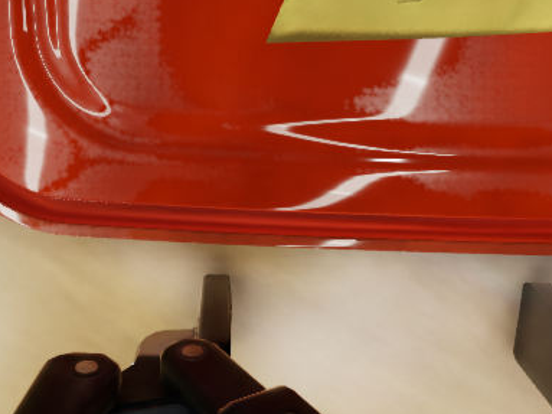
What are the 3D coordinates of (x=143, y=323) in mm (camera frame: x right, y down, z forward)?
(-35, 31, 162)

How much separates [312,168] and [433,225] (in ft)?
0.12

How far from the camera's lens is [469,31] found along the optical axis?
0.13 meters

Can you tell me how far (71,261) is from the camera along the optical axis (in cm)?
15.7

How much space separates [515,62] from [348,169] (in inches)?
1.61

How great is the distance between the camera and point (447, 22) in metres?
0.13

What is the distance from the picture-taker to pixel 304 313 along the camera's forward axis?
16.3 centimetres

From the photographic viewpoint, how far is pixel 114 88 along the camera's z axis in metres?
0.13

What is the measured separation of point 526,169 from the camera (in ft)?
0.46

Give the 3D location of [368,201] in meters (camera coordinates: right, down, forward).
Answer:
(0.020, -0.001, 0.140)

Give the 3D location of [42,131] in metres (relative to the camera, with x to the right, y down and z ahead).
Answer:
(-0.052, -0.017, 0.133)

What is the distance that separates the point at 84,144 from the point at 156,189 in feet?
0.06

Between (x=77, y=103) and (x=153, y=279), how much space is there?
51 mm

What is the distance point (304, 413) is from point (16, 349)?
10.4cm

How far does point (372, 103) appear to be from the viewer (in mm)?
134

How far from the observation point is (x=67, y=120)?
5.22 inches

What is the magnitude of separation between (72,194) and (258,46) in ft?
0.17

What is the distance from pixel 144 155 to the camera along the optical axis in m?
0.14
